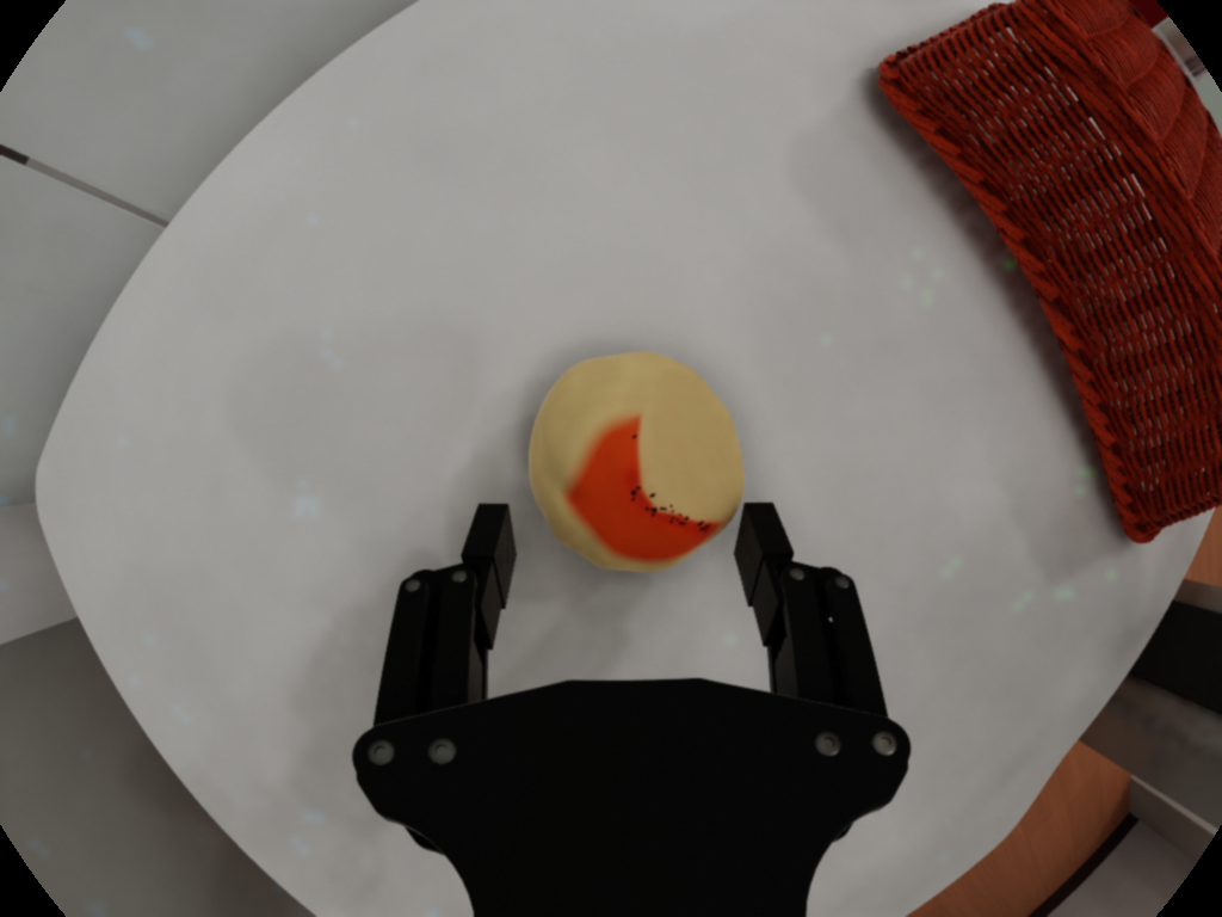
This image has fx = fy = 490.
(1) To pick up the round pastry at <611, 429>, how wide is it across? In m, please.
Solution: about 0.056m
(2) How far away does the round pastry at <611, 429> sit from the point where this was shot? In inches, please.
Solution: about 4.3in
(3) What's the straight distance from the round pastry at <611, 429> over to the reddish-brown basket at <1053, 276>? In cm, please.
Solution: about 18.8cm
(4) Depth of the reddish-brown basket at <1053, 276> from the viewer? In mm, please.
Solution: about 128mm
